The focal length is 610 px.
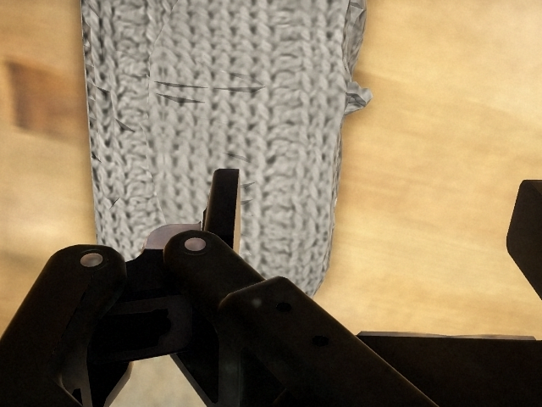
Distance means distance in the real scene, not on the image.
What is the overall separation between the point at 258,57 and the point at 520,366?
151 millimetres

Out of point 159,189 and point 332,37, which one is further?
point 159,189

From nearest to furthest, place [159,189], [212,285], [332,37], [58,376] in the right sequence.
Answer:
[58,376]
[212,285]
[332,37]
[159,189]

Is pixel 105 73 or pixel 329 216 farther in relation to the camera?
pixel 329 216

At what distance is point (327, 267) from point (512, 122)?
0.306ft

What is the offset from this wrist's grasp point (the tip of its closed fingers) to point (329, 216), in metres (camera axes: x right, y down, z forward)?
(-0.005, 0.009, 0.070)

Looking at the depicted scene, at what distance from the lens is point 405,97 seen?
0.23 metres

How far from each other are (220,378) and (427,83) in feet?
0.54

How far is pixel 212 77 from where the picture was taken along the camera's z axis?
0.712 ft

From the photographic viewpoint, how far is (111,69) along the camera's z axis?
0.22m

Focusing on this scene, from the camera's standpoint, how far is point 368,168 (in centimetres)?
24.5

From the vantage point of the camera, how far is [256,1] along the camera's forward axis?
20.9 cm

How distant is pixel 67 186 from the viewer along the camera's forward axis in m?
0.24

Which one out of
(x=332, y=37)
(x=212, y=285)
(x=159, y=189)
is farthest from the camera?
(x=159, y=189)

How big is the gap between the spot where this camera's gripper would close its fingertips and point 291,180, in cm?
6.7

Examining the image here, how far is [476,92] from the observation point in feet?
0.77

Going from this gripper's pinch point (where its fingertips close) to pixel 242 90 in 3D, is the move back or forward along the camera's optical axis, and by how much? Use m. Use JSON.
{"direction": "forward", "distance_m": 0.049}

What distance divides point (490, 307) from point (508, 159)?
7.0 cm

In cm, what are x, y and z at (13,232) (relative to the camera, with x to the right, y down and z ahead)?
(-10.5, 1.2, 25.0)

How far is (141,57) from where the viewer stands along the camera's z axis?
217mm

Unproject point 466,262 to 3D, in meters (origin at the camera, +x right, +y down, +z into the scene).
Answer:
(0.084, 0.025, 0.264)

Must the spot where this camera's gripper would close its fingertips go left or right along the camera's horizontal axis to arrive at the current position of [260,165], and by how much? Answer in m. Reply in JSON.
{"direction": "left", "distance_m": 0.032}

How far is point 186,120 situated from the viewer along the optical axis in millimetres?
224

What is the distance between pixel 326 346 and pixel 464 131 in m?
0.18

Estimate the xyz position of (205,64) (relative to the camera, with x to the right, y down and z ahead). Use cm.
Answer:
(-2.3, -4.9, 21.6)

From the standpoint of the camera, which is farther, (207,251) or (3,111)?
(3,111)
